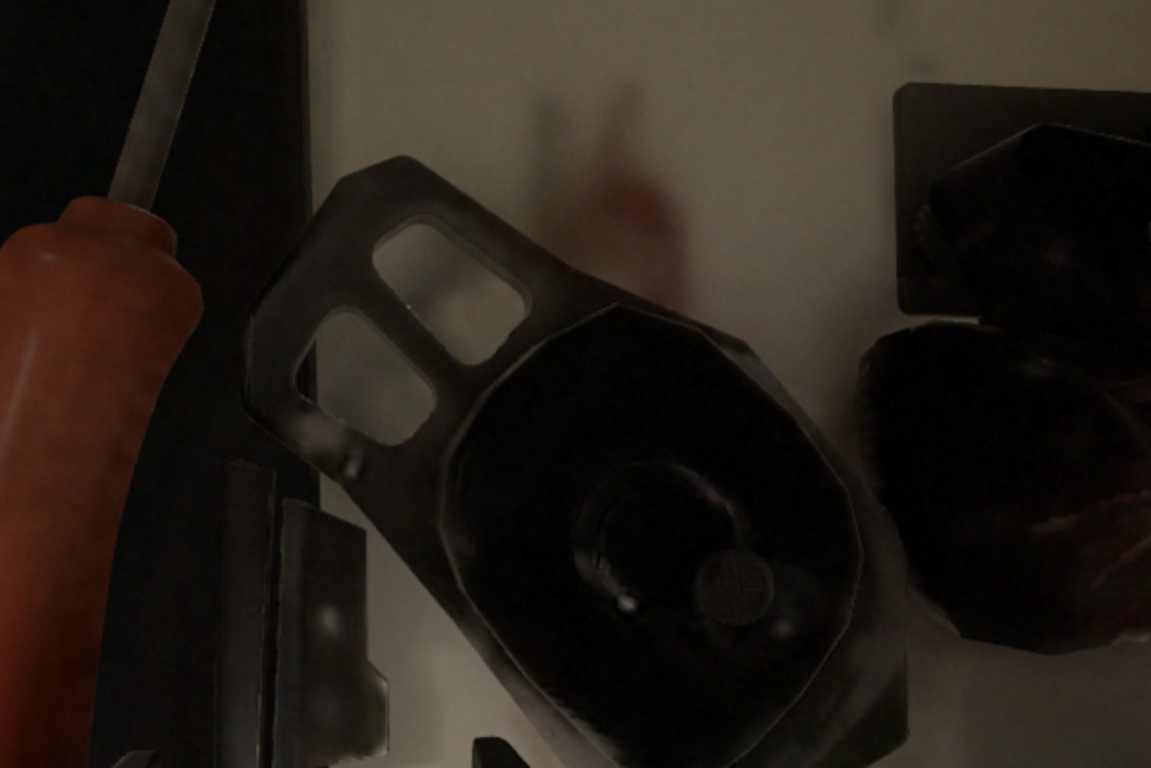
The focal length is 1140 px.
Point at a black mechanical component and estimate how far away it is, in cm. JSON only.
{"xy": [652, 485], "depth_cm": 12.5}
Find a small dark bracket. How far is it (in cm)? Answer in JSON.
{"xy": [330, 647], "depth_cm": 13.8}
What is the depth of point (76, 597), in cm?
12.1
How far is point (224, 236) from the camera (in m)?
0.146
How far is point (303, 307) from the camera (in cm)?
13.8
